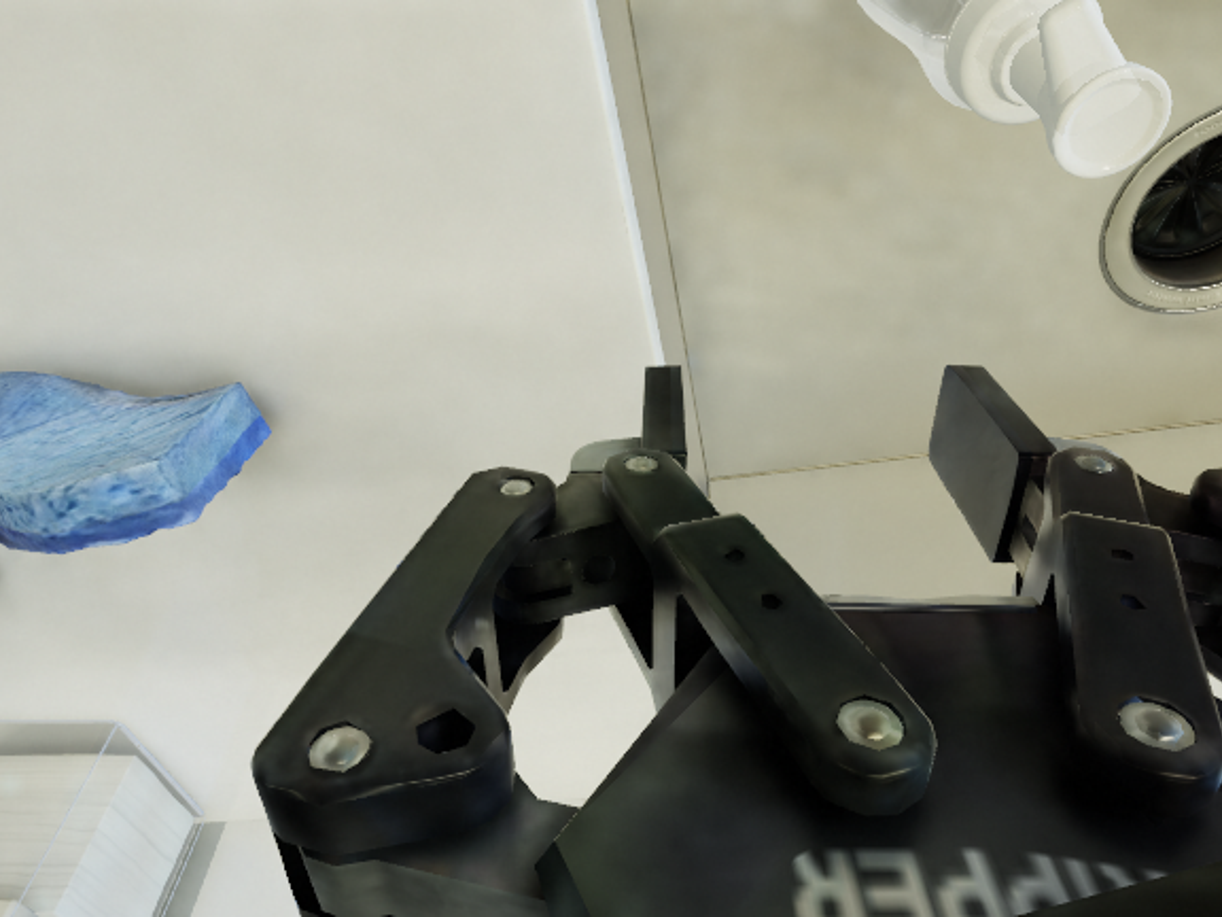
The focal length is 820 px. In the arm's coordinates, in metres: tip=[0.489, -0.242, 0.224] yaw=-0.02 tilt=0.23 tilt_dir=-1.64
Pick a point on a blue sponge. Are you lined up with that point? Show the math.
Blue sponge: at (100, 451)
Spot straight below the gripper: (724, 36)
Error right in the picture ≈ -0.190 m
Error up in the picture ≈ -0.051 m
Picture right, in the arm's axes = (cos(yaw), sin(yaw)) = (cos(-0.02), sin(-0.02)) = (1.000, -0.020)
Picture up, in the arm's axes = (-sin(yaw), cos(yaw)) = (0.020, 1.000)
Move = error right · picture right + error up · picture up = -0.190 · (1.000, -0.020) + (-0.051) · (0.020, 1.000) = (-0.191, -0.047) m
Goal = tip + move = (0.489, -0.242) + (-0.191, -0.047) = (0.298, -0.289) m
Distance to move = √((-0.191)² + (-0.047)²) = 0.197 m
Lined up (within 0.02 m)? 0.197 ≥ 0.02, so no
